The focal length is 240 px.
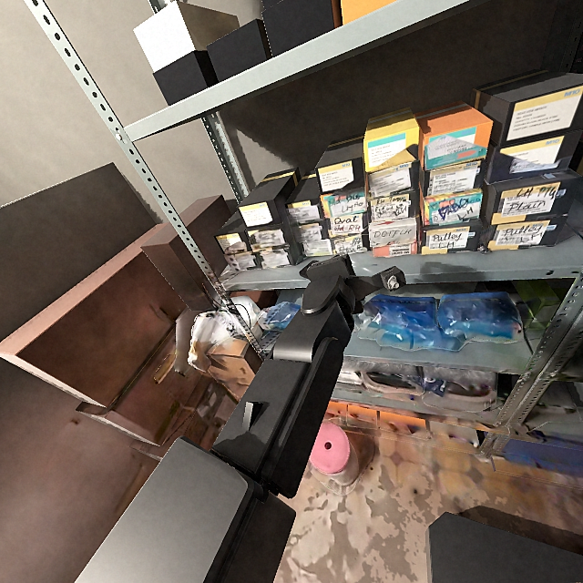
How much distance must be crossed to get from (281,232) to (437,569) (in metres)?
1.24

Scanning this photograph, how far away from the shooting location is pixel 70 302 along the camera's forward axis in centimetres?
80.1

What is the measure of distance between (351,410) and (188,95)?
152.1 centimetres

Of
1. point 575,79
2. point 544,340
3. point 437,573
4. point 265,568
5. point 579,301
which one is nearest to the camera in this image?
point 265,568

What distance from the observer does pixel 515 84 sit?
19.35 inches

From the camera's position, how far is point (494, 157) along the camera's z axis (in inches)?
18.21

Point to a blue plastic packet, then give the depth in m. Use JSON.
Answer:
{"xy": [468, 311], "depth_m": 0.734}

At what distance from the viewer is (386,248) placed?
632 mm

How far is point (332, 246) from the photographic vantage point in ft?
2.31

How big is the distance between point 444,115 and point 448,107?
0.07m

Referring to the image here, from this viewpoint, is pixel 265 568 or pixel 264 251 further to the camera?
pixel 264 251

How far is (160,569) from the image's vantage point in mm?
132

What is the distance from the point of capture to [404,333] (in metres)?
0.80

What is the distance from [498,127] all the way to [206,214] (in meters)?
0.82

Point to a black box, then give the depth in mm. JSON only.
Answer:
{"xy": [546, 202], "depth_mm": 462}

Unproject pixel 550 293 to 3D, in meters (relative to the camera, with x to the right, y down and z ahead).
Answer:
(0.768, 0.007, 0.703)

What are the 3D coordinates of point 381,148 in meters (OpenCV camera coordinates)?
(0.193, -0.306, 0.510)

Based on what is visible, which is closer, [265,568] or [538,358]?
[265,568]

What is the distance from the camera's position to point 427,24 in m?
0.55
